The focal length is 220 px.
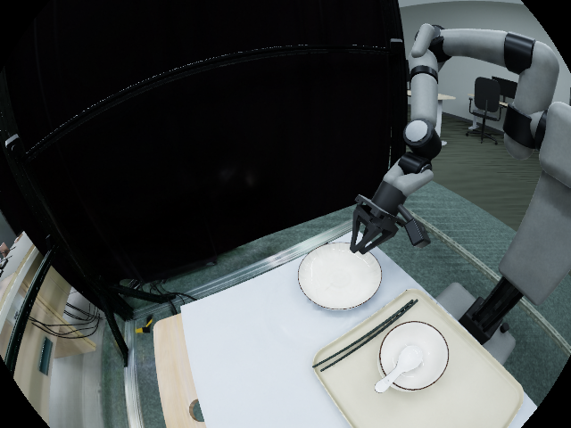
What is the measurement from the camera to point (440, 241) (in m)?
1.21

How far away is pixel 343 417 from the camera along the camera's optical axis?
229 mm

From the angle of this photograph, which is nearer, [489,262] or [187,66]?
[187,66]

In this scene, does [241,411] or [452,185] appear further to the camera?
[452,185]

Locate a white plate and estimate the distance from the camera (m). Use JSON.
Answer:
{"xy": [335, 283], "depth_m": 0.448}

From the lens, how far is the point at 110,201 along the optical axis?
2.864 feet

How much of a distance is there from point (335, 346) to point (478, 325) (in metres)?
0.65

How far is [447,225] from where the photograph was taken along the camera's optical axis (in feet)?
4.30

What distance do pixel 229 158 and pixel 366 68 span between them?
3.237 ft

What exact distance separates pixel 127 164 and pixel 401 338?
1185mm

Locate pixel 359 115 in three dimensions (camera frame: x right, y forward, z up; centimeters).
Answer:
(46.3, 123.1, 62.0)

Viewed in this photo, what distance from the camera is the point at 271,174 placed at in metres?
1.25

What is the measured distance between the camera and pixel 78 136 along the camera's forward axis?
0.64 m

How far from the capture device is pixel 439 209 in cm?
146.6

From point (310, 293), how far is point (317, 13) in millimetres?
1236

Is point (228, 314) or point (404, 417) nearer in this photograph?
point (404, 417)

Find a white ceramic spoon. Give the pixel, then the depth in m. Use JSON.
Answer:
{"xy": [407, 355], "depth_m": 0.275}

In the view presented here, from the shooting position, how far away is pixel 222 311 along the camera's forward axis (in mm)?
435

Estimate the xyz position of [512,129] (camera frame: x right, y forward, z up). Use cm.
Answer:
(43.8, 23.5, 16.3)
